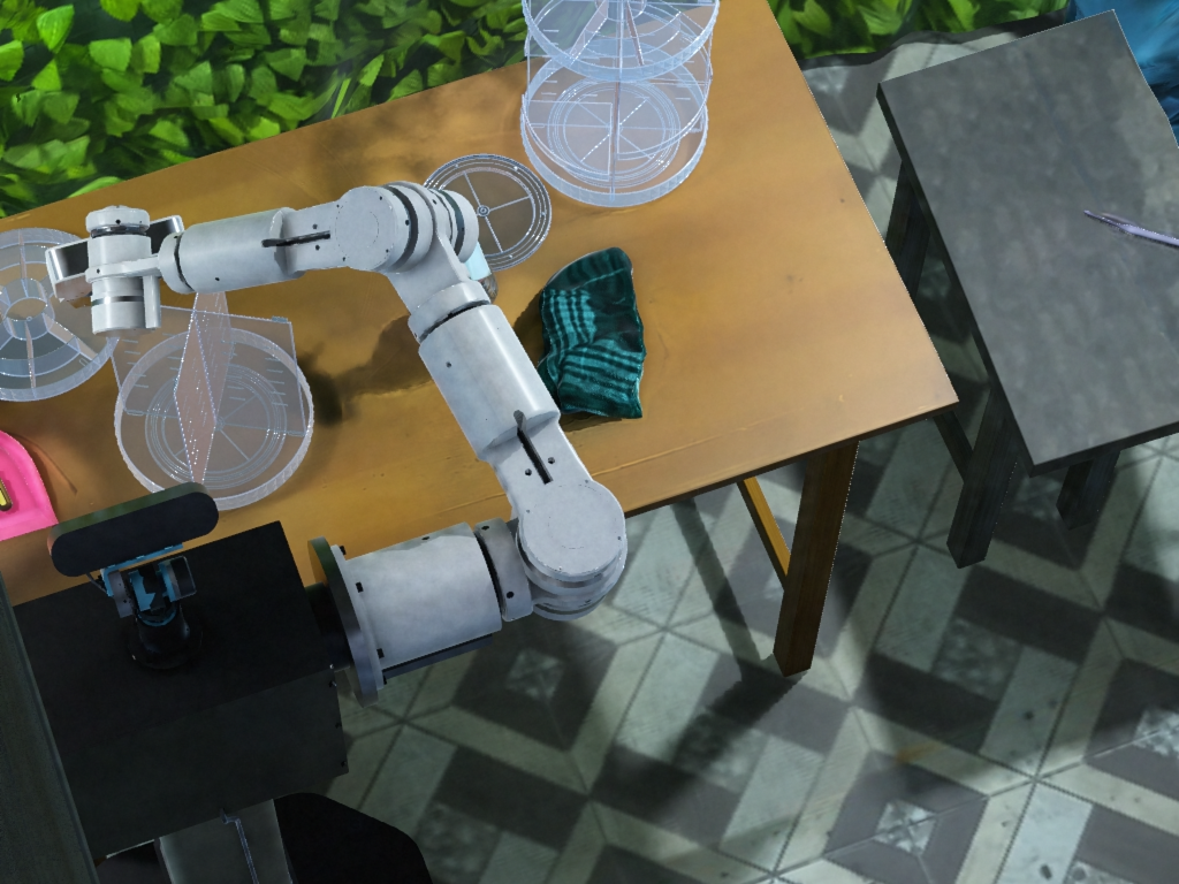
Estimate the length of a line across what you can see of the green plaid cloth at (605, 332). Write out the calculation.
True span ≈ 12.4 cm
Endpoints: (542, 331), (643, 333)
Span in pixels = √((643 − 542)² + (333 − 331)²) = 101 px
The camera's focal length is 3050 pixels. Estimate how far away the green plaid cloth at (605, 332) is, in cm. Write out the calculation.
Distance from the camera = focal length × true span ÷ span in pixels = 3050 × 12.4 ÷ 101 = 374.5 cm
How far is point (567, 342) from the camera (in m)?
3.587
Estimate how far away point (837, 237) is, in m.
3.734
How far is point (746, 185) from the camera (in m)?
3.766
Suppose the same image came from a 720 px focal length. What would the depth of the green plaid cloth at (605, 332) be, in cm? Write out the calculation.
Distance from the camera = focal length × true span ÷ span in pixels = 720 × 12.4 ÷ 101 = 88.4 cm
